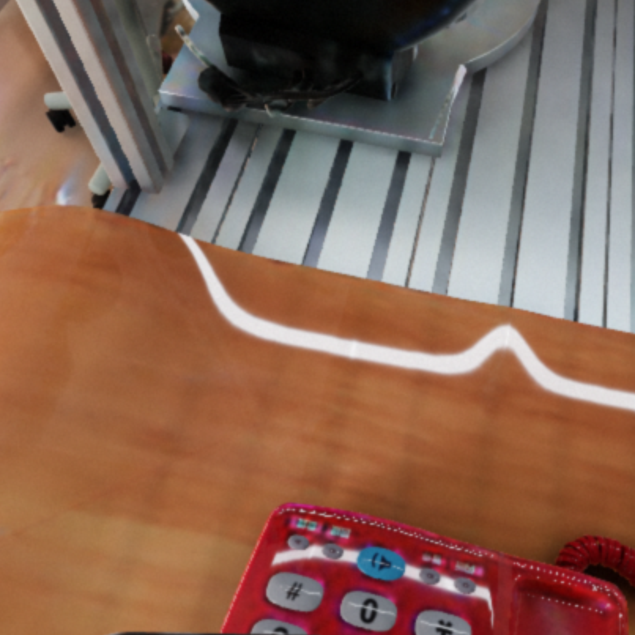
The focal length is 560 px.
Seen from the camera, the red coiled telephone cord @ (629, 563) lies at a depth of 9.0 in.
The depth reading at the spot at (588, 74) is 17.4 in.
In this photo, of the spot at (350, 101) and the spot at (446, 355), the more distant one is the spot at (350, 101).
